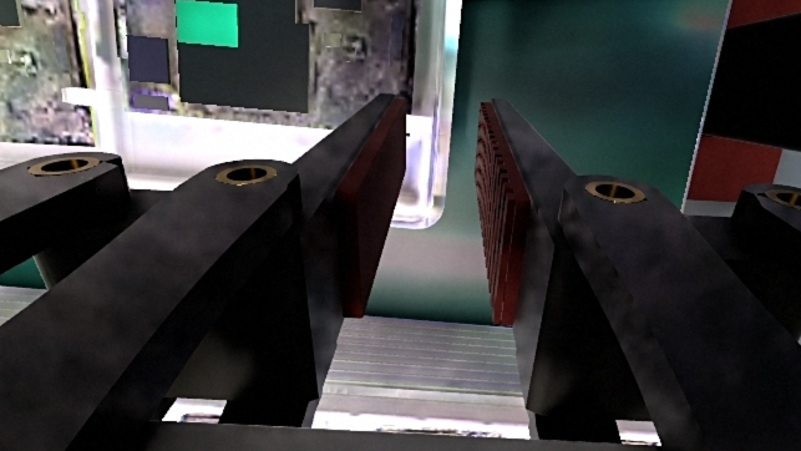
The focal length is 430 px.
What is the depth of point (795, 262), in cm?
4.0
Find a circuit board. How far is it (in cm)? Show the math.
Location: (294, 41)
Opposite edges: (114, 25), (415, 52)
Size in the image = √((415 − 114)² + (52 − 25)²) = 302 px
True size ≈ 9.6 cm
Distance = focal length × true size ÷ size in the image = 430 × 9.6 ÷ 302 = 13.7 cm
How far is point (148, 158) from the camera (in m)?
0.151
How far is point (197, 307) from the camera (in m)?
0.029
